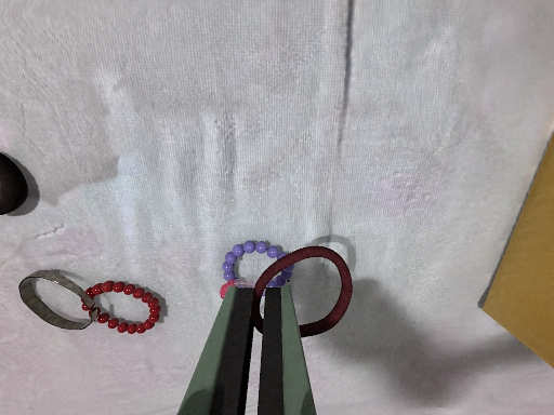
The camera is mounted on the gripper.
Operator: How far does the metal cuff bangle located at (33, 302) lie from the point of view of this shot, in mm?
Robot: Estimated at 187 millimetres.
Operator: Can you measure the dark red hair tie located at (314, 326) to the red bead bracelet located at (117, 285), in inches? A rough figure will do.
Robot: Approximately 6 inches.
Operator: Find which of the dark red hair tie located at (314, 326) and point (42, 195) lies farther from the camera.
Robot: It's point (42, 195).
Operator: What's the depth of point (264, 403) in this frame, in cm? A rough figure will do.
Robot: 6 centimetres or so.
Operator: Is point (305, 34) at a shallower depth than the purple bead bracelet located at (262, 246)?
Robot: yes
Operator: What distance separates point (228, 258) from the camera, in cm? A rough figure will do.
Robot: About 16 centimetres.
